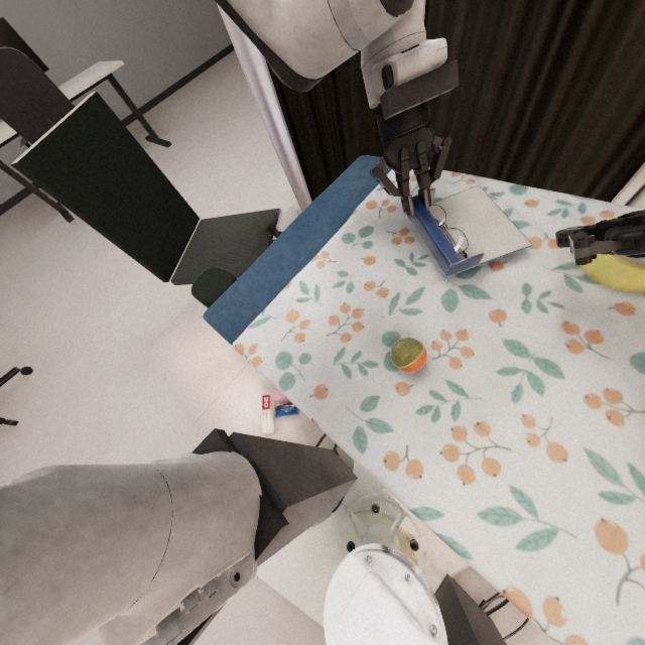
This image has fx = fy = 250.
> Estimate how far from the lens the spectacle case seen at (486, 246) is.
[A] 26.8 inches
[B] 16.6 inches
B
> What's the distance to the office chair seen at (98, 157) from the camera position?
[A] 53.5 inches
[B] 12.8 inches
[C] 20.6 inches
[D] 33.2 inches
D
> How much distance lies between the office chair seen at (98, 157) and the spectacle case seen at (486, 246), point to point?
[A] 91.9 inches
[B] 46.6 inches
B
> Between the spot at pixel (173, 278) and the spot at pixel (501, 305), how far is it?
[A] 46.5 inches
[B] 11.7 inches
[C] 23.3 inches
A
